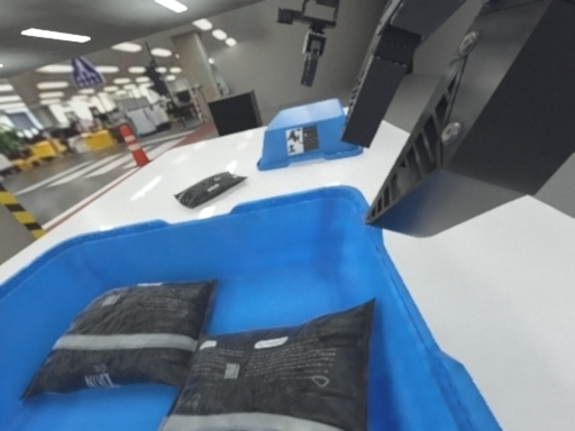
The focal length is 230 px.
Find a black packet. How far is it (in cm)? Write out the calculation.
Location: (191, 198)
Edge pixels: (179, 204), (235, 174)
Apparent size = sqrt((235 - 179)^2 + (204 - 174)^2) = 64 px
Real size: about 12.3 cm
Distance = focal length * real size / apparent size = 230 * 12.3 / 64 = 44.2 cm
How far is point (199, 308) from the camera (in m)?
0.20
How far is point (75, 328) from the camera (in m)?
0.19
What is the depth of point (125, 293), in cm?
20.8
